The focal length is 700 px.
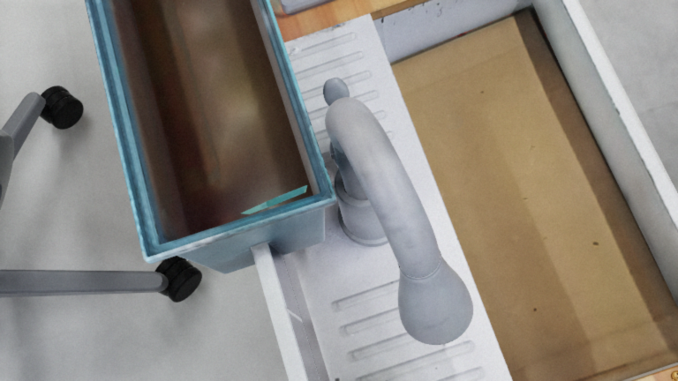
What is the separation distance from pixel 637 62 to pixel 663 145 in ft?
0.481

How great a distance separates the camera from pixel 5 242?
118.4 cm

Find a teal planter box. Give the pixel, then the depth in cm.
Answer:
(237, 144), 42.9 cm

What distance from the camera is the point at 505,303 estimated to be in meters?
0.578

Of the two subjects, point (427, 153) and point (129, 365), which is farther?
point (129, 365)

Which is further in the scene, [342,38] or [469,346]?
[342,38]

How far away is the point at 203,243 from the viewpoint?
34.2 cm

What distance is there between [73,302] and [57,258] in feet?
0.268

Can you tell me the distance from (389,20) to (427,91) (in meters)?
0.084

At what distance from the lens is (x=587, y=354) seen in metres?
0.547

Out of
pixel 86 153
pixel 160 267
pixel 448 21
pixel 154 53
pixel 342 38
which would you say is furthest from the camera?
pixel 86 153

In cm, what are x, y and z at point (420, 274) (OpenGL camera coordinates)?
(3.6, -3.7, -30.8)

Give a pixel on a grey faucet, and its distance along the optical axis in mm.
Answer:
[436,300], 323 mm

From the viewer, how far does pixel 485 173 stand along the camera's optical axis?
0.606 meters

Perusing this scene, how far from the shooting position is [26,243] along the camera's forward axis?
1.178m

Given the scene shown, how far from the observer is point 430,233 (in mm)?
298

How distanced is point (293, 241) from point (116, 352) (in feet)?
2.549

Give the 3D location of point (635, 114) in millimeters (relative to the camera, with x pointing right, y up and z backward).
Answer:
(221, 57, -521)

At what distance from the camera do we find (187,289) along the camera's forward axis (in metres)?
1.084
